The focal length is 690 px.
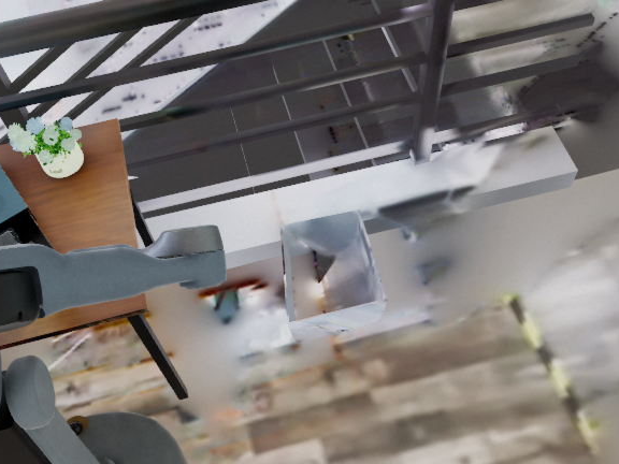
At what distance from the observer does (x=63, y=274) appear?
1060 millimetres

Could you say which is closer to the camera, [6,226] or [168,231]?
[168,231]

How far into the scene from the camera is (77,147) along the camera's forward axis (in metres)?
1.751

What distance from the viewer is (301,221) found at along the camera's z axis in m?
2.324

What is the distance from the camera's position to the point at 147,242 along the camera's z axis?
229.8cm

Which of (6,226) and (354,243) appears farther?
(354,243)

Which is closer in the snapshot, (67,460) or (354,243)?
(67,460)

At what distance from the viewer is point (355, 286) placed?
2.392m

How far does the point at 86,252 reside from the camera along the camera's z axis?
111.5 cm

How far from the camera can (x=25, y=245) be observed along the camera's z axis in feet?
3.449

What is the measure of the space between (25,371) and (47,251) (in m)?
0.365

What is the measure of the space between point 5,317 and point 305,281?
1481 mm

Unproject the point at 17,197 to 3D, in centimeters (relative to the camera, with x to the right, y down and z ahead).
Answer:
(-71.0, -8.5, 166.3)

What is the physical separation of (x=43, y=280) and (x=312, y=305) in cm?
140.1

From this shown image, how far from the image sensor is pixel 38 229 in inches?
66.03

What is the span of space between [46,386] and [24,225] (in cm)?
49.0

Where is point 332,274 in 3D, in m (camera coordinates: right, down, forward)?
(0.081, 0.149, 2.421)
